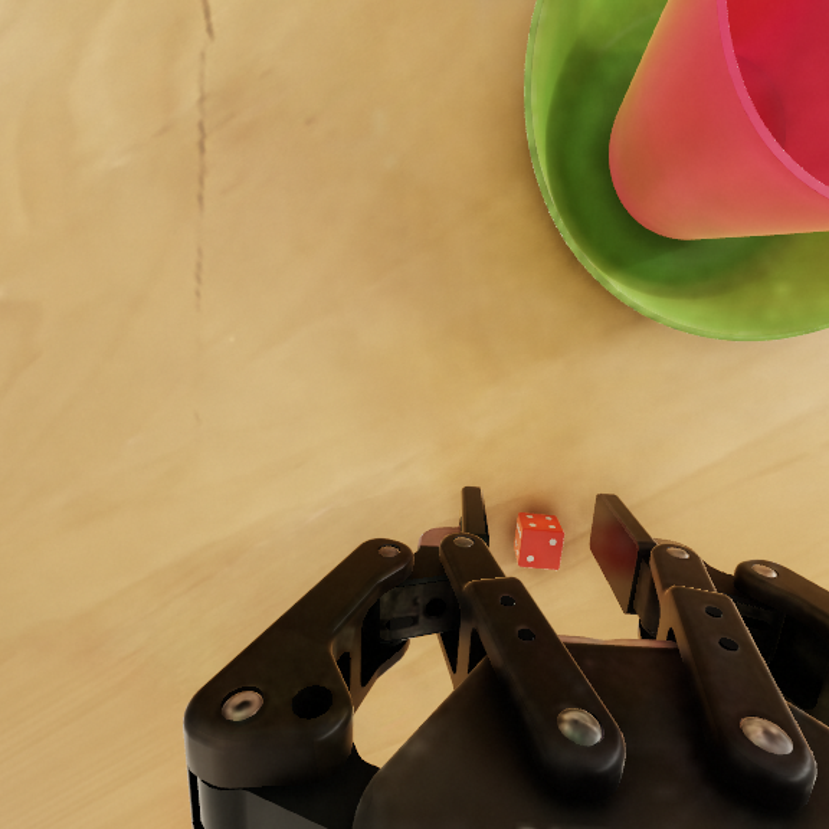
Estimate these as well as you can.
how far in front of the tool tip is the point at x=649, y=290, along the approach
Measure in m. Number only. 0.011
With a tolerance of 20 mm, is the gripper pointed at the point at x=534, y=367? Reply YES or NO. NO
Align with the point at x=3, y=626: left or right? left
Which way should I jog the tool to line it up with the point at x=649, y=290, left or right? right
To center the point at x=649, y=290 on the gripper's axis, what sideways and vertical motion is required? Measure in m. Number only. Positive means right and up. [0.037, 0.077]
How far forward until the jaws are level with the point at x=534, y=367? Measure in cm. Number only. 1.8
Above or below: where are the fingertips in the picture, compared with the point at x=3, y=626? above
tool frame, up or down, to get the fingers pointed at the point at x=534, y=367 up
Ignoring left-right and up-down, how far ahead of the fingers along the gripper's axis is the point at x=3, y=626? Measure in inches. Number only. 0.6
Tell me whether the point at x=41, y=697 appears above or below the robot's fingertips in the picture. below
